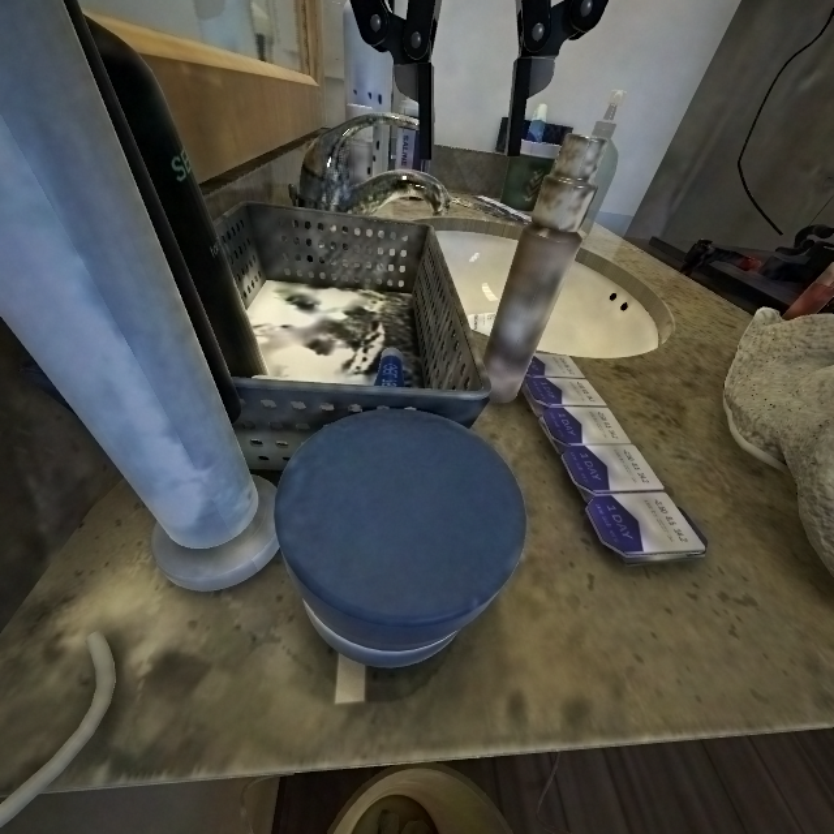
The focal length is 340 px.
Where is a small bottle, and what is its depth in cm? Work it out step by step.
Position in the image: (512, 344)
Edge pixels: (500, 302), (547, 322)
Apparent size = √((547 - 500)² + (322 - 302)²) = 51 px
Actual size ≈ 2.7 cm
Depth = focal length · actual size / apparent size = 340 · 2.7 / 51 = 18.0 cm
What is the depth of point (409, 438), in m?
0.108
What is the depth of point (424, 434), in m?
0.110
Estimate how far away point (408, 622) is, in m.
0.070
